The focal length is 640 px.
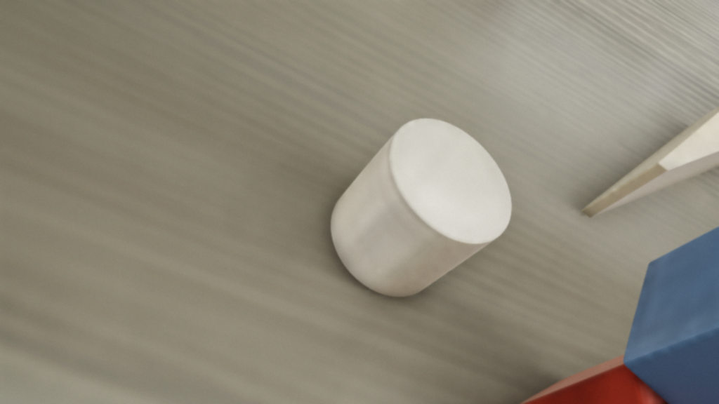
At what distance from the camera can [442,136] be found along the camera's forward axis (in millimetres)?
136

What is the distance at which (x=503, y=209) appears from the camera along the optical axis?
5.26 inches

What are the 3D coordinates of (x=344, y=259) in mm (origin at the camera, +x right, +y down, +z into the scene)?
(-3, 13, 144)

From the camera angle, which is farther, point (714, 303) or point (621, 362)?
point (621, 362)

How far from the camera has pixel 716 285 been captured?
10.6 cm

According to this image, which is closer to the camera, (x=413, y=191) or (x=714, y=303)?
(x=714, y=303)

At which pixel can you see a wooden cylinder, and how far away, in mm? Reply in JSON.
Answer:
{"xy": [407, 192], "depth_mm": 124}

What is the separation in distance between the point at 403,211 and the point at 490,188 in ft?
0.073

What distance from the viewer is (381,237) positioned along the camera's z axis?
0.132m

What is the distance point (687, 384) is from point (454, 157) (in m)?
0.060

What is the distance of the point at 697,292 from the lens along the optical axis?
10.9 cm

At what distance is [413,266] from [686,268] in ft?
0.168

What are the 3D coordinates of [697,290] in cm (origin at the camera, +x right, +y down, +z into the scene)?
(5.8, 1.5, 11.0)

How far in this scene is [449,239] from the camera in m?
0.124

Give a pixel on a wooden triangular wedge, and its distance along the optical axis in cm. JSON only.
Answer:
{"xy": [701, 142], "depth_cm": 18.9}

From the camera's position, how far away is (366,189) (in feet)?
0.438

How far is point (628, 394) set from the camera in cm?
11.5

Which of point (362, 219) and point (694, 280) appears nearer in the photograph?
point (694, 280)
